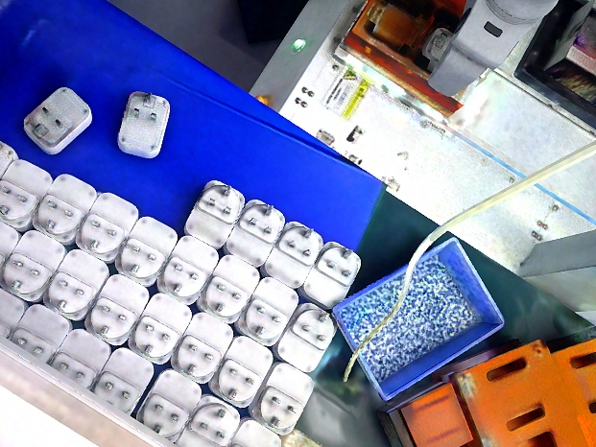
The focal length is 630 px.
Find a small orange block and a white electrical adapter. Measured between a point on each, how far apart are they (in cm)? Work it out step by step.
Small orange block: at (422, 419), depth: about 77.8 cm
White electrical adapter: at (125, 307), depth: about 76.5 cm
Gap in the image plane: about 39.2 cm
Depth gap = 77.8 - 76.5 = 1.3 cm
Total distance = sqrt(gap in the image plane^2 + depth gap^2) = sqrt(39.2^2 + 1.3^2) = 39.2 cm
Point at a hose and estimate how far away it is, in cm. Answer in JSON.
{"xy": [479, 207], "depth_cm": 39.1}
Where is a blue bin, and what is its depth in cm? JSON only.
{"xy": [480, 297], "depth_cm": 82.5}
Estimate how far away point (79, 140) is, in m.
0.83
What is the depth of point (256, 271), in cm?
79.4
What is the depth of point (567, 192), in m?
0.93
